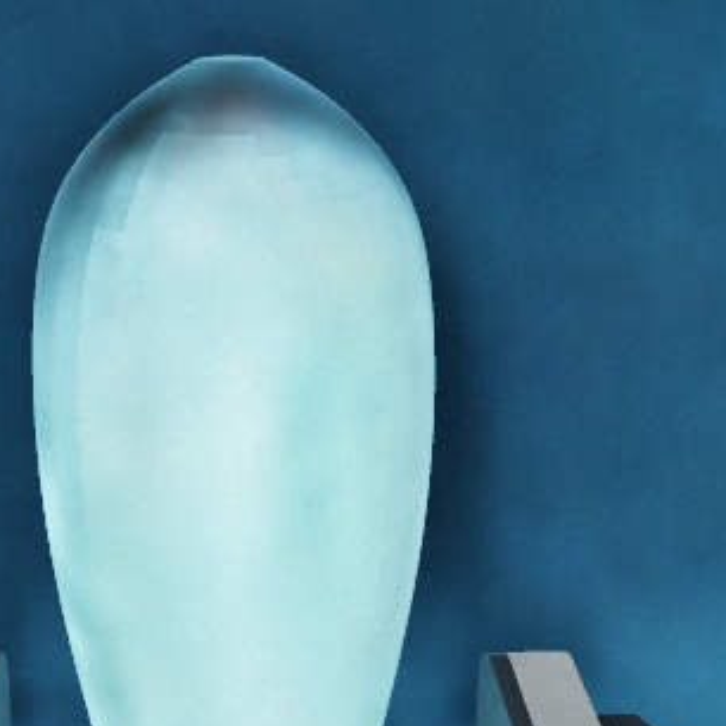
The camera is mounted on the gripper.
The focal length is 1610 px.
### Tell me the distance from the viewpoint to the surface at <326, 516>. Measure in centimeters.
Roughly 11.4 cm.

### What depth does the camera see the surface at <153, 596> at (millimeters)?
Estimated at 115 mm.

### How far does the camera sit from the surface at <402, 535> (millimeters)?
It's roughly 120 mm from the lens.

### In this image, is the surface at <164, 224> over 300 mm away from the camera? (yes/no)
no

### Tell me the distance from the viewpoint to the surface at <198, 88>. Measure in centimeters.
Looks like 11.3 cm.

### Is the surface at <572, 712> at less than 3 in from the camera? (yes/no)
no

